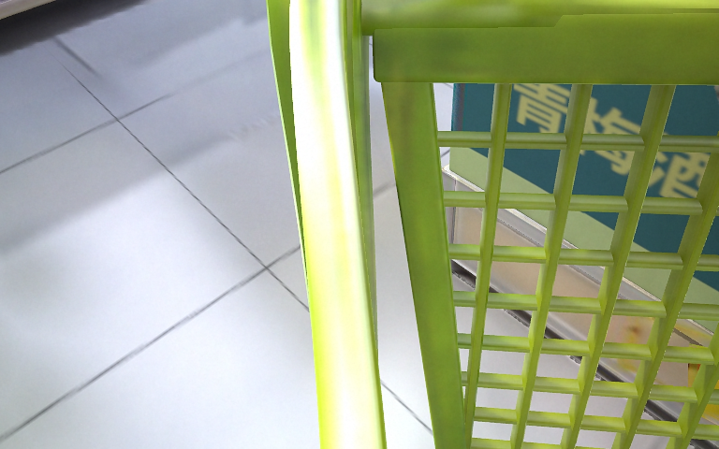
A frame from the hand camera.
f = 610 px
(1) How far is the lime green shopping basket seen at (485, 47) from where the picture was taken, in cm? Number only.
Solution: 17.5
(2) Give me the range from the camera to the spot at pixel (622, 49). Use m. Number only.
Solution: 0.170
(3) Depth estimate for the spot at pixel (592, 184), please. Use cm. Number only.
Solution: 67.8
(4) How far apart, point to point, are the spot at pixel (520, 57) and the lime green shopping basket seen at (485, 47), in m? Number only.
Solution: 0.011
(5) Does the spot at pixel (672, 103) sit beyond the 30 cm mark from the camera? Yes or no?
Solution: Yes.
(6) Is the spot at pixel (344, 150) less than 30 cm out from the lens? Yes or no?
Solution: Yes.
